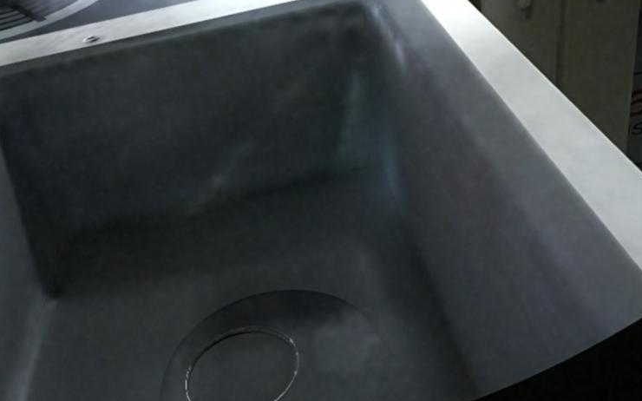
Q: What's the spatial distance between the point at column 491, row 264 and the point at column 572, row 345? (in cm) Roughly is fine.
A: 4
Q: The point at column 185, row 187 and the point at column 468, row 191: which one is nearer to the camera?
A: point at column 468, row 191
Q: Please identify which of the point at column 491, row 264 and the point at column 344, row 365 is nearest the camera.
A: point at column 491, row 264
